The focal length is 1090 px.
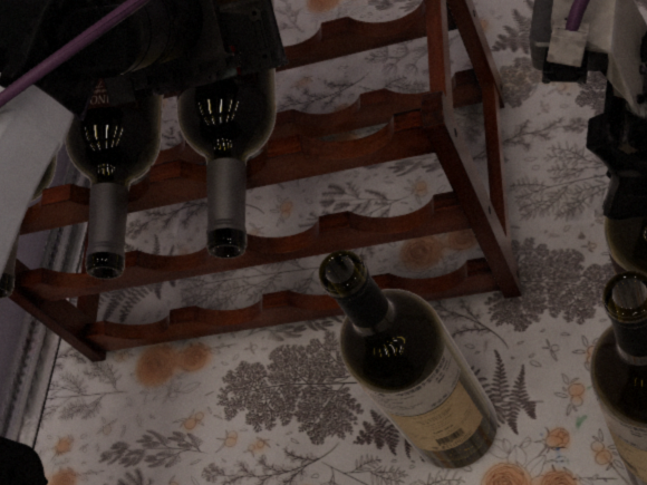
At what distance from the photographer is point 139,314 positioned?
43.31 inches

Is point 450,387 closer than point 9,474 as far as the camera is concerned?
No

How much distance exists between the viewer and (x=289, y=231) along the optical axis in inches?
42.74

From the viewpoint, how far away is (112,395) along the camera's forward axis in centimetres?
106.4

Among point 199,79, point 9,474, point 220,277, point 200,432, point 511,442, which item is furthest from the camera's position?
point 220,277

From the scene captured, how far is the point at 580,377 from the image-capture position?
2.982ft

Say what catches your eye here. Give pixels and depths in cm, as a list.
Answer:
- green wine bottle (383,330): 73.4 cm
- brown wooden wine rack (453,7): 94.4 cm

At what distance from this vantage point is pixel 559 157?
101.8 centimetres

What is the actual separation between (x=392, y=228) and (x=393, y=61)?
1.031ft

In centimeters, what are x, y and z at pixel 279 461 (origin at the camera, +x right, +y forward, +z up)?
(-3.9, 96.7, -19.4)

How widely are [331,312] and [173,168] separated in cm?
25.3

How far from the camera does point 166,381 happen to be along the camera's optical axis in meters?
1.050

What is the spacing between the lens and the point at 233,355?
1038 mm

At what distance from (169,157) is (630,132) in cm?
65.0

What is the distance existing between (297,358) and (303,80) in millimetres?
325

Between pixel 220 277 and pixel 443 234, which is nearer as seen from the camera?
pixel 443 234

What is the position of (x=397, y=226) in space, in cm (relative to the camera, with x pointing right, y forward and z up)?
(6.0, 88.4, 1.3)

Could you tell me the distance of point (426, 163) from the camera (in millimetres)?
1067
